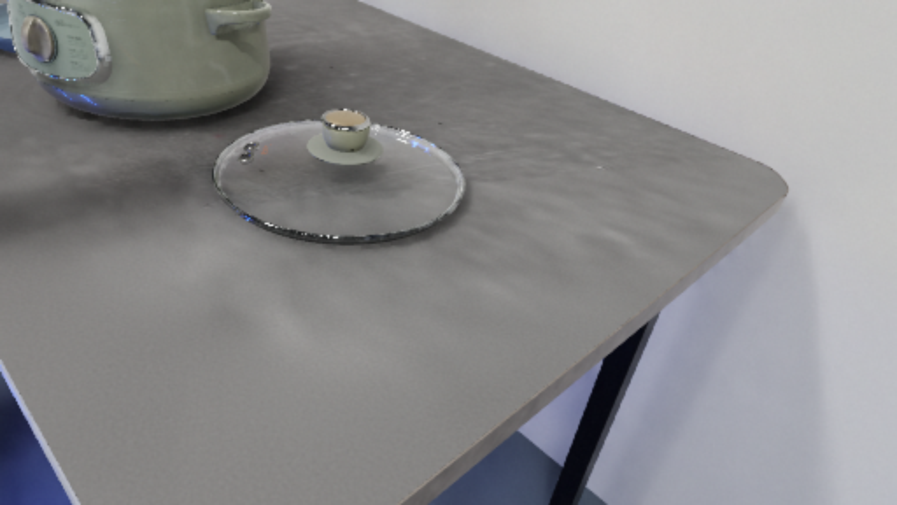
Prompt: camera to the lid @ (409, 181) distance pls
Use a full sentence.
Response: The depth of the lid @ (409, 181) is 541 millimetres.

Prompt: Give the true size of the lid @ (409, 181) along its longest axis. Use a full sentence.
Response: Measured end to end, the lid @ (409, 181) is approximately 234 millimetres.

